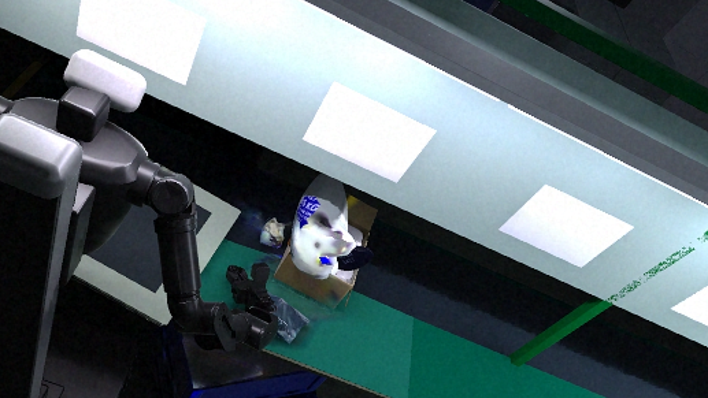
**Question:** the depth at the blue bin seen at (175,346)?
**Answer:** 2.14 m.

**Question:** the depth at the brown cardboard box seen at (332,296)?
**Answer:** 1.96 m.

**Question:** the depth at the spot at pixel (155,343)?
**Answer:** 2.35 m.

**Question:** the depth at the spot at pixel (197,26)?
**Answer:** 1.43 m.

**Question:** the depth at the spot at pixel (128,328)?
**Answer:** 2.38 m.

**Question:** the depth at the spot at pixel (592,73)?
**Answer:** 1.39 m.

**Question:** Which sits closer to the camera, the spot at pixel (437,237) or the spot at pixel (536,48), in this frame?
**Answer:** The spot at pixel (536,48).

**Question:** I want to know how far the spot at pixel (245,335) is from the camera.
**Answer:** 1.54 m.

